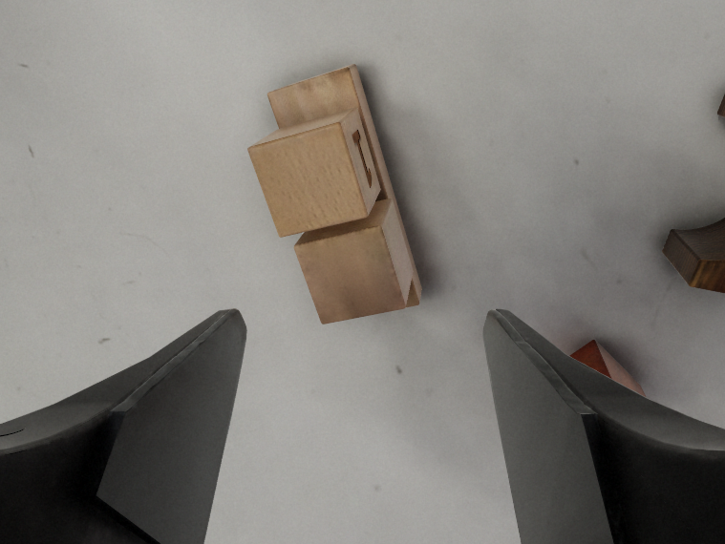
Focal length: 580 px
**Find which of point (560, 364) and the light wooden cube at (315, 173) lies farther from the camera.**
the light wooden cube at (315, 173)

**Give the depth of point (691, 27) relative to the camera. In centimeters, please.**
It's about 18.3 cm away.

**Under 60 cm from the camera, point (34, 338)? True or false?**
True.

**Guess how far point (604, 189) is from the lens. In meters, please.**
It's roughly 0.208 m from the lens.

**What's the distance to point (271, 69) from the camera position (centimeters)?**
Its depth is about 21.0 cm.

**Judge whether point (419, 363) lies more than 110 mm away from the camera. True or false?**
True.

